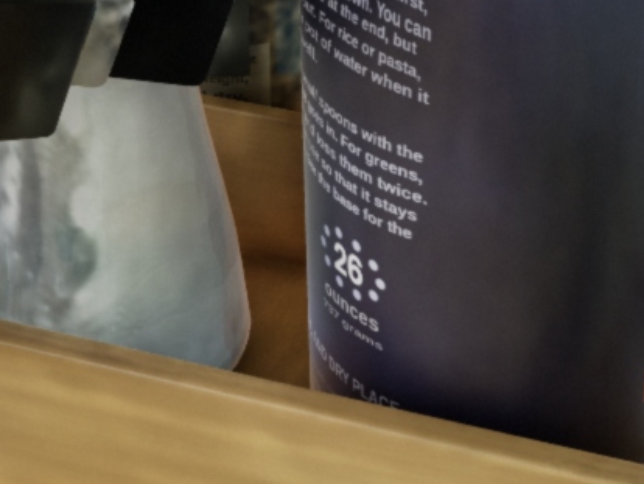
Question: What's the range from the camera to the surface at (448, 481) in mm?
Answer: 353 millimeters, roughly.

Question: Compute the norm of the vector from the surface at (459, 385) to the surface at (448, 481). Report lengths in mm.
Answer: 18 millimeters or so.

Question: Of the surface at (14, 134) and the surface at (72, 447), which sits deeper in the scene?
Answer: The surface at (72, 447) is further.

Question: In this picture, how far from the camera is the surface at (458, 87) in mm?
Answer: Its depth is about 316 millimeters.

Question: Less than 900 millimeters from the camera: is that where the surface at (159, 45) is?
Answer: Yes

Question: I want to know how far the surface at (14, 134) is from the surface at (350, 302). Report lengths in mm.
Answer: They're about 76 millimeters apart.

